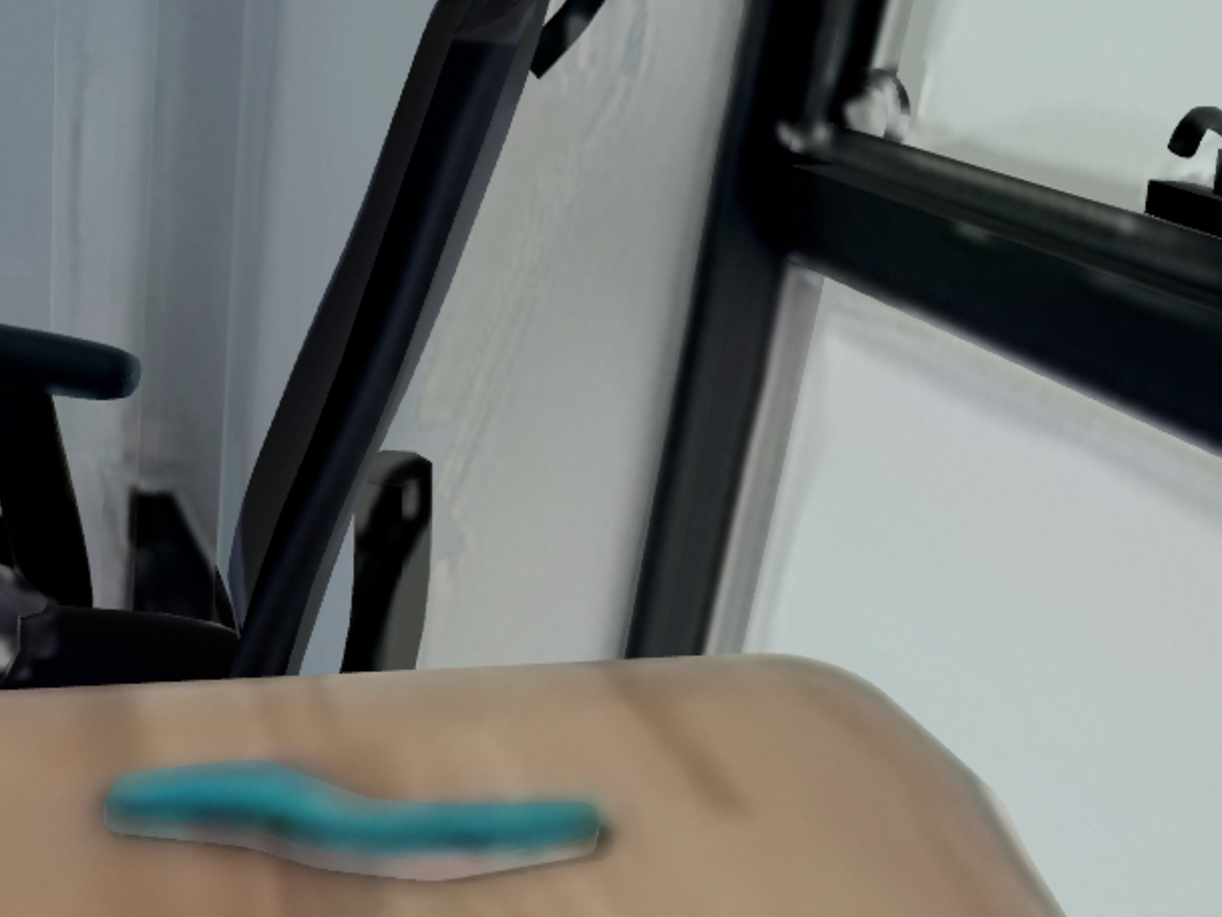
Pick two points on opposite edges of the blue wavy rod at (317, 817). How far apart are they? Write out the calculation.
Actual size ≈ 17.1 cm
Edges: (110, 791), (588, 853)
Apparent size = √((588 − 110)² + (853 − 791)²) = 482 px
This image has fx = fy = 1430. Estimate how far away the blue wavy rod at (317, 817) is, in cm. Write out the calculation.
Distance = focal length × actual size ÷ apparent size = 1430 × 17.1 ÷ 482 = 50.7 cm
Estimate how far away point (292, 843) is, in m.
0.492
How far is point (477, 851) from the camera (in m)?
0.503
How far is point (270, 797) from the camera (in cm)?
51.4
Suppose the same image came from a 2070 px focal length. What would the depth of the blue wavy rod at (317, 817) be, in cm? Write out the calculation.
Distance = focal length × actual size ÷ apparent size = 2070 × 17.1 ÷ 482 = 73.4 cm
